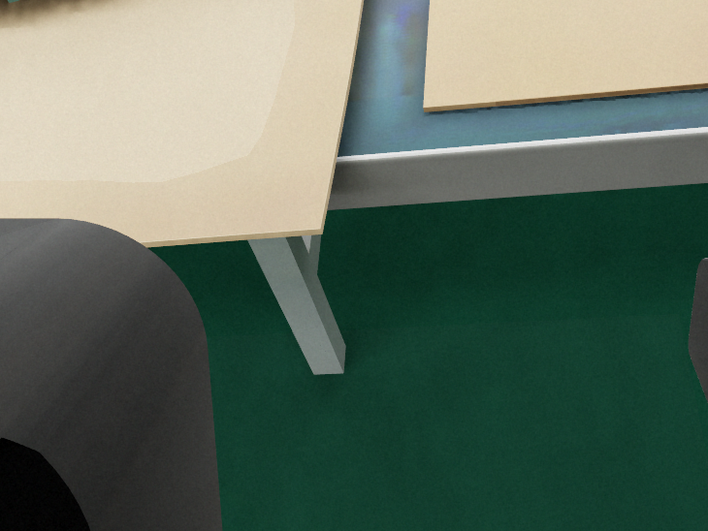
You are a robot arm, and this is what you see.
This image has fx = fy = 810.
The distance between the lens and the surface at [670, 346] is 988 millimetres.
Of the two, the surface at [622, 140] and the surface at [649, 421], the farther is the surface at [649, 421].
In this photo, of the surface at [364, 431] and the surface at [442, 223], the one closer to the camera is the surface at [364, 431].
